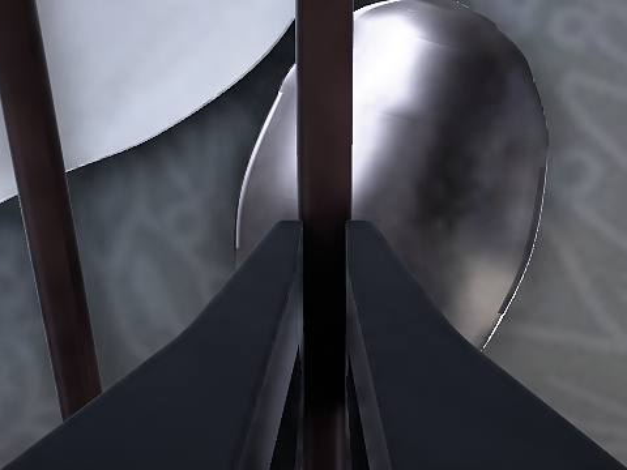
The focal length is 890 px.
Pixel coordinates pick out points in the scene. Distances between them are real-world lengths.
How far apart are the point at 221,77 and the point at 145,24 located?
1.6cm

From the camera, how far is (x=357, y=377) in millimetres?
78

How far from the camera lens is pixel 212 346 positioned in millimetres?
67

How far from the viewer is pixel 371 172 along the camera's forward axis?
0.12 metres

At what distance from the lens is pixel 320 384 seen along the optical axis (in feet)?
0.34

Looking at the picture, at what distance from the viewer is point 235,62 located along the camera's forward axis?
11.5cm

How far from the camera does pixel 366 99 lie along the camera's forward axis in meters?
0.12

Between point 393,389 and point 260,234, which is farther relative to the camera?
point 260,234

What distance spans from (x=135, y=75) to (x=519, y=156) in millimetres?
53

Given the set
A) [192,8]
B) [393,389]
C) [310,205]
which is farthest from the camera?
[192,8]

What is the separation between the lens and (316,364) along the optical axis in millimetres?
103

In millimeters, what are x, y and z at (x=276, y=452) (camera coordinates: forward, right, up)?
(91, -4, -22)

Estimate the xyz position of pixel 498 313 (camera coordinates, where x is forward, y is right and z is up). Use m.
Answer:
(0.123, 0.026, -0.011)

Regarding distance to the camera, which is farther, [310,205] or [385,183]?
[385,183]

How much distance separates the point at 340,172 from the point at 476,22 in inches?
1.19

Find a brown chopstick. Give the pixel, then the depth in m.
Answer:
(52,212), 0.109 m

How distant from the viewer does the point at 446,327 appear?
0.07 metres
